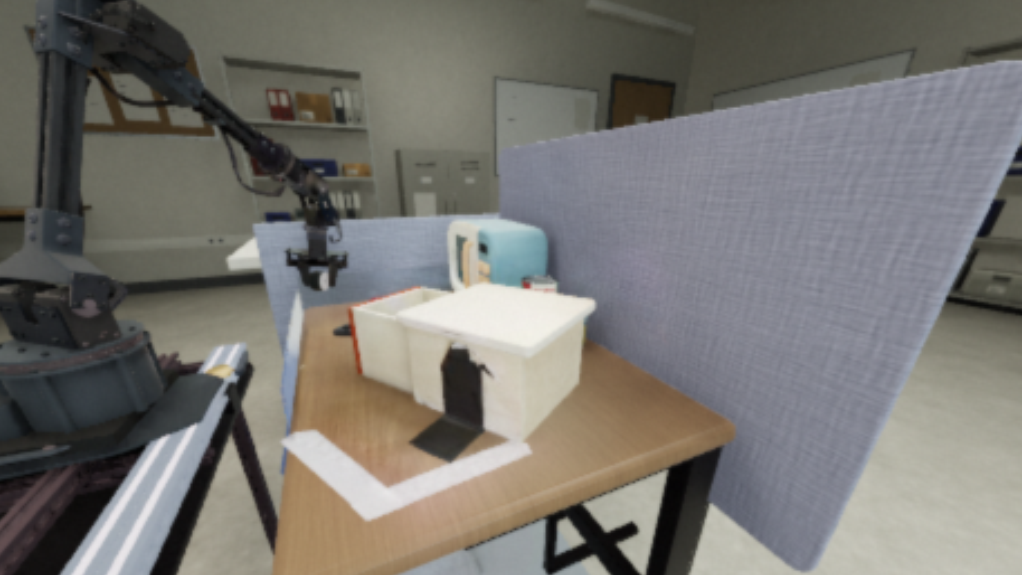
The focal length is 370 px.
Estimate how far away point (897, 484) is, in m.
1.18
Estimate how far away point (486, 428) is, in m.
0.35
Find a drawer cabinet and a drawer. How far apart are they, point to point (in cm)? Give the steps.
Drawer cabinet: pixel (497, 383), depth ≈ 32.0 cm
Drawer: pixel (372, 345), depth ≈ 41.9 cm
Gap across the image ≈ 14.8 cm
Depth gap = 41.9 - 32.0 = 9.9 cm
Total distance = sqrt(gap across the image^2 + depth gap^2) = sqrt(14.8^2 + 9.9^2) = 17.8 cm
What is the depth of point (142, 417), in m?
0.36
